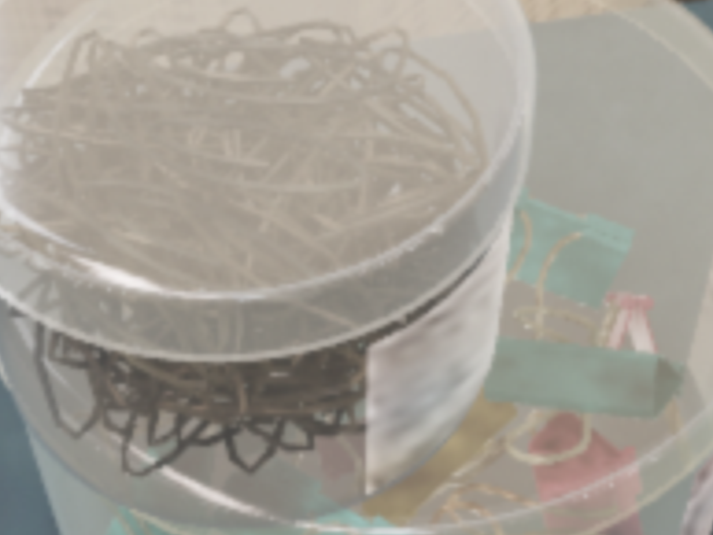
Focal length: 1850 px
distance camera to the spot at pixel column 422, row 370 - 7.4 in
the spot at pixel column 367, row 418 camera depth - 7.4 in
depth at the spot at pixel column 415, row 385 - 7.4 in
the spot at pixel column 374, row 481 distance to camera - 7.8 in
